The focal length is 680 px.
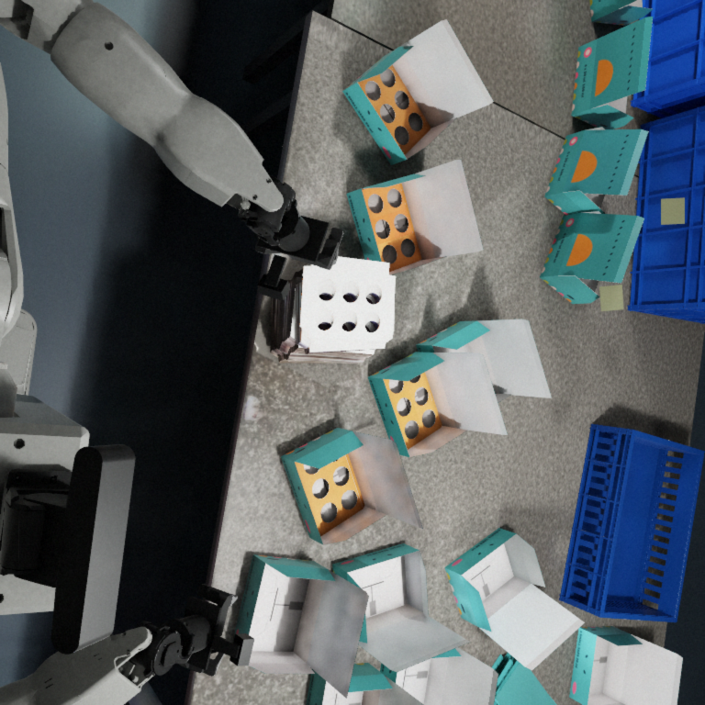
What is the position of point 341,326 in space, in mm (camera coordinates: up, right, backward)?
(54, -22, -1397)

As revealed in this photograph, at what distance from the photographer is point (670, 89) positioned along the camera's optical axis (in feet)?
6.21

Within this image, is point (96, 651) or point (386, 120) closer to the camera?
point (96, 651)

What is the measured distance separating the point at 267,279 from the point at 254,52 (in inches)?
50.74

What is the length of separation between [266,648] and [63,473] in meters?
0.91

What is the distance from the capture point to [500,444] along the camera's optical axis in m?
1.75

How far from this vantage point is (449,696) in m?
1.57

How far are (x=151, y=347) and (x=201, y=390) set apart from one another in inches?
7.55

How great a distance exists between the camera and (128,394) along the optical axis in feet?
6.14

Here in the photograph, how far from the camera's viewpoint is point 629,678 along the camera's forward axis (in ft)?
6.33

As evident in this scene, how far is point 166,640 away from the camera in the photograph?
1.01m

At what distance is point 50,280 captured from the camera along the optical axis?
1762 mm

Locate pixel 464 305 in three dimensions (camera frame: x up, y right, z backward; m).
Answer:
(0.117, 0.277, -1.679)

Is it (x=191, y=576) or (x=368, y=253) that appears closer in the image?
(x=368, y=253)

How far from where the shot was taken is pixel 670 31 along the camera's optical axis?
1923 mm

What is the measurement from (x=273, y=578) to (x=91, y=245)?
1009mm

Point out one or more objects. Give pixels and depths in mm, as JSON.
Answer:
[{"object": "teal box", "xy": [421, 636], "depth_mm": 1452}, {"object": "white holed insert", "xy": [355, 271], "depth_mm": 1357}]

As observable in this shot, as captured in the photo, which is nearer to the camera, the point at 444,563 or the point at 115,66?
the point at 115,66
